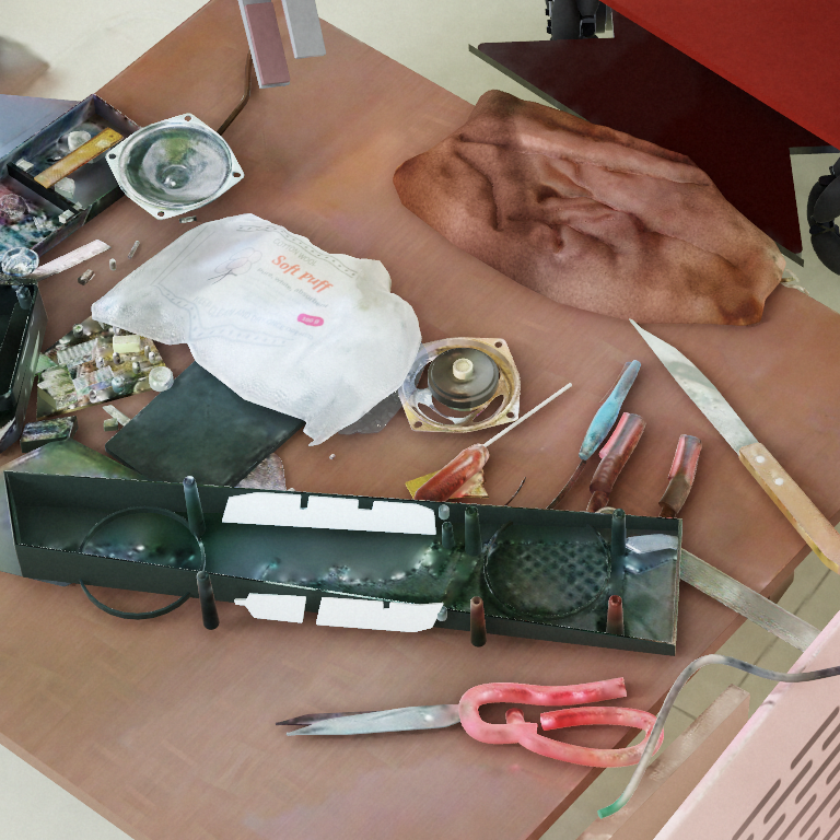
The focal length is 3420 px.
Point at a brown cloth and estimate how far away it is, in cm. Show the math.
Pixel: (590, 251)
Edges: (419, 154), (776, 285)
Apparent size = sqrt((776 - 419)^2 + (285 - 154)^2) = 380 px
Real size: about 27.2 cm
Distance from the camera = focal length * real size / apparent size = 3420 * 27.2 / 380 = 244.8 cm
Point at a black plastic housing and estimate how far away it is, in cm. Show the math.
Pixel: (580, 581)
Edges: (13, 540), (679, 584)
Apparent size = sqrt((679 - 13)^2 + (584 - 540)^2) = 667 px
Real size: about 43.6 cm
Distance from the camera = focal length * real size / apparent size = 3420 * 43.6 / 667 = 223.6 cm
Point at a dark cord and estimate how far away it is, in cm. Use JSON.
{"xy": [727, 662], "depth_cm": 207.0}
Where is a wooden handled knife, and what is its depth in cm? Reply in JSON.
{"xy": [746, 447], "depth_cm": 227.2}
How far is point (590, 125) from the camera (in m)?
2.45
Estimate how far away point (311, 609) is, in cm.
220.1
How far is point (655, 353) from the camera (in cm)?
233.6
